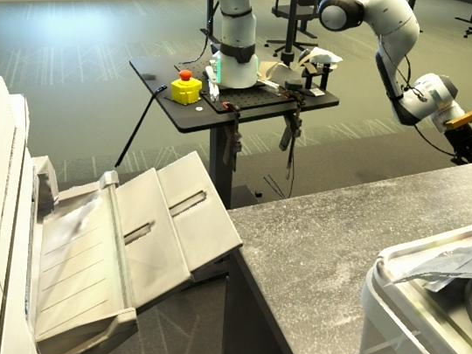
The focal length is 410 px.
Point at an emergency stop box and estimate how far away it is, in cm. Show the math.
Location: (186, 91)
Opposite edges: (172, 82), (201, 99)
Size in pixels = √((201 − 172)² + (99 − 82)²) = 34 px
True size ≈ 11.5 cm
Distance = focal length × true size ÷ size in pixels = 410 × 11.5 ÷ 34 = 138.7 cm
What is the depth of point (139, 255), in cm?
70.1
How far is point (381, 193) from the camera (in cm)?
88.8
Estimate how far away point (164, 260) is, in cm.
67.0
